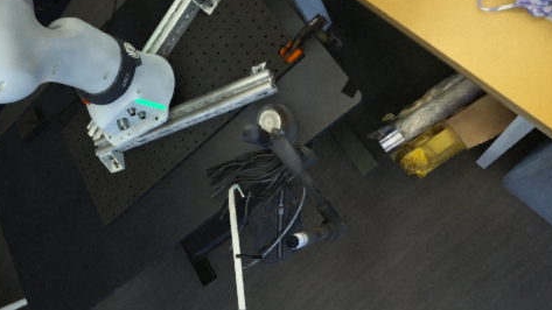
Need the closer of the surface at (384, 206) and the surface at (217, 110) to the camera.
I'd say the surface at (217, 110).
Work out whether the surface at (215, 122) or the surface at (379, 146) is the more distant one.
Probably the surface at (379, 146).
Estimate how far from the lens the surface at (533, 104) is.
I'd say 62.1 centimetres.
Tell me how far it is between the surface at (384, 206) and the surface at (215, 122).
That's roughly 81.3 centimetres.
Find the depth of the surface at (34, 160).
That's 101.7 centimetres.
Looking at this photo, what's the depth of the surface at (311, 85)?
Depth: 75.5 centimetres.
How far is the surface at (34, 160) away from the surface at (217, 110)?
Around 61.9 centimetres.
